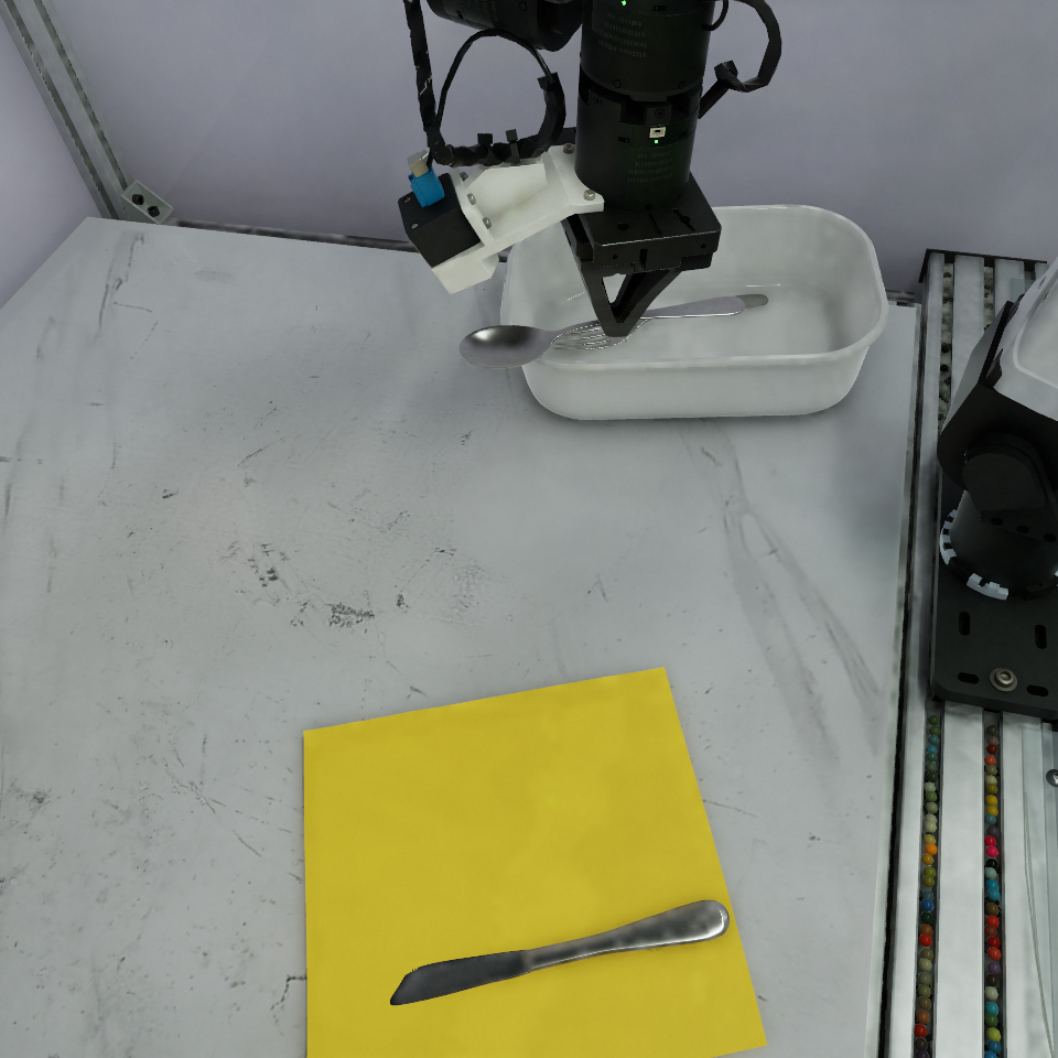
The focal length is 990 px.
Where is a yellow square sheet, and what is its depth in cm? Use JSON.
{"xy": [484, 856], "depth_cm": 49.5}
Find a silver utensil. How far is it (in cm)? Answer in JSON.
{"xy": [500, 338], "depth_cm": 57.5}
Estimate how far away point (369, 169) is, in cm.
85.7
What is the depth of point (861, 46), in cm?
68.2
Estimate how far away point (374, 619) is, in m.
0.59
